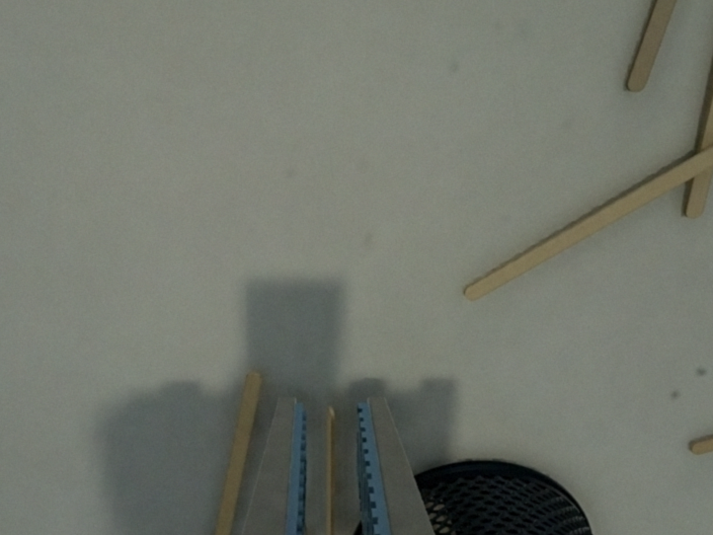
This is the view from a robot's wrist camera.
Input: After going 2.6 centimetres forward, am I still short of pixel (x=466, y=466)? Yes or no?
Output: No.
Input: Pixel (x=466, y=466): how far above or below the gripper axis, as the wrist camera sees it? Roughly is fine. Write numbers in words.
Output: Two centimetres down.
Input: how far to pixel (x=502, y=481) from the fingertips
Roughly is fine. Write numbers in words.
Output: Six centimetres.
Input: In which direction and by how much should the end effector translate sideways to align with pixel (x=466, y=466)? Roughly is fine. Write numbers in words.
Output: Four centimetres to the right.
